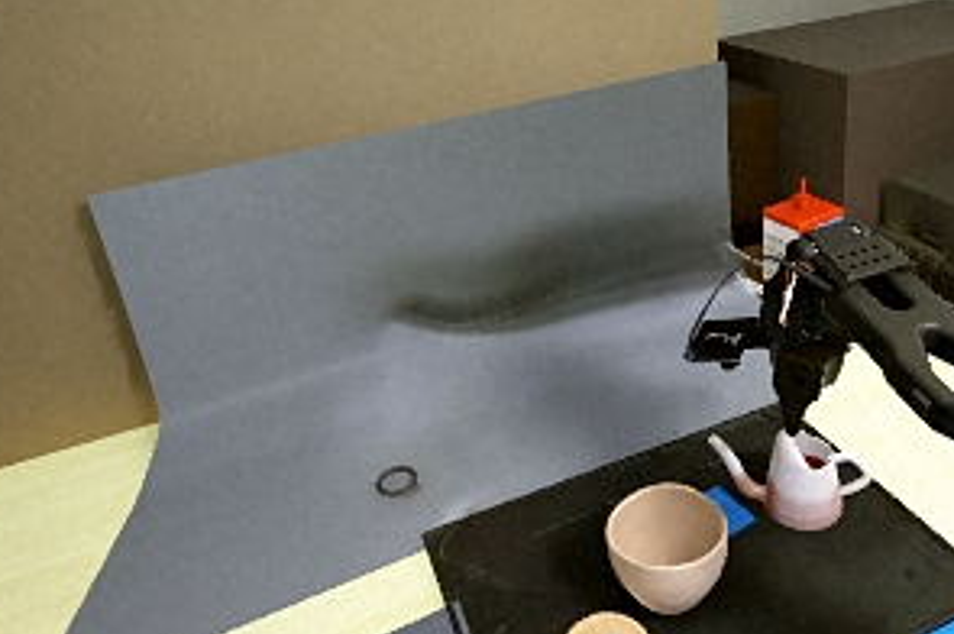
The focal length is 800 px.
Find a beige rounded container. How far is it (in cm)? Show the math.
Position in the image: (687, 557)
Endpoints: (624, 499), (711, 586)
Size in the image = √((711 - 624)² + (586 - 499)²) = 123 px
Actual size ≈ 8.3 cm
Distance = focal length × actual size / size in the image = 800 × 8.3 / 123 = 54.0 cm
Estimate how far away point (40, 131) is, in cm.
72.7
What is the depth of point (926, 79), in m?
0.965
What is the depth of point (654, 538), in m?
0.601
